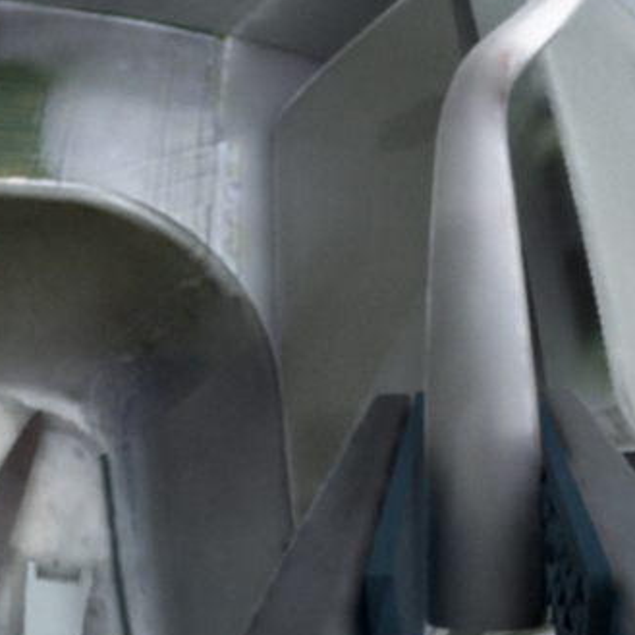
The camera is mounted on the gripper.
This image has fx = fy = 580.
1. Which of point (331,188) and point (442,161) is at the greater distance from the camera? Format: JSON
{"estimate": "point (331,188)"}
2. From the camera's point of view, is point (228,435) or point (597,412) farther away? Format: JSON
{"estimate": "point (228,435)"}
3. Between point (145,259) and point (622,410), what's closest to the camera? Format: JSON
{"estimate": "point (622,410)"}
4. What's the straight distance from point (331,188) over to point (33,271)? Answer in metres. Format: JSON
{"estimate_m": 0.174}
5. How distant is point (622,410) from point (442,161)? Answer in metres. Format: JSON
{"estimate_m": 0.087}
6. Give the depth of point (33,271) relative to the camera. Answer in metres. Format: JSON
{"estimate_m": 0.303}
